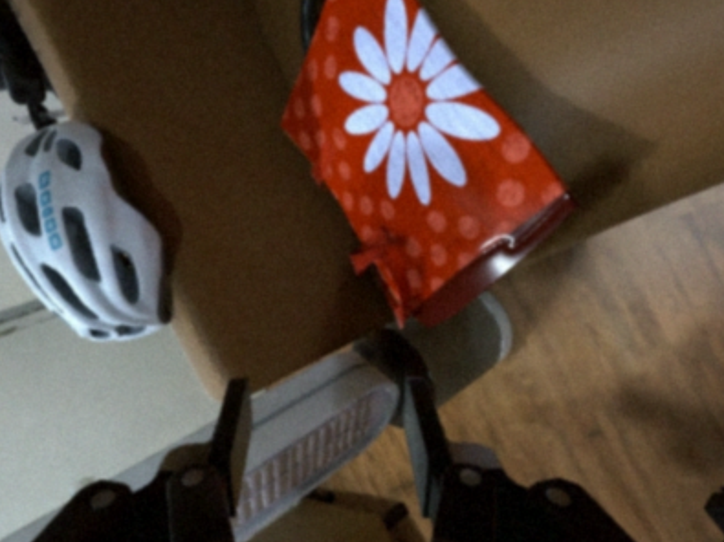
What's the distance to pixel column 569, row 200 from the camera position, in centimeters?
Approx. 32.7 cm.
What is the distance between the red bag seen at column 405, row 200 and pixel column 341, row 361, measured point to point, in centimeters?
Approx. 48.0 cm.
Pixel column 81, row 312: how much farther than pixel column 492, row 211, in centimeters?
Approx. 6.2 cm.
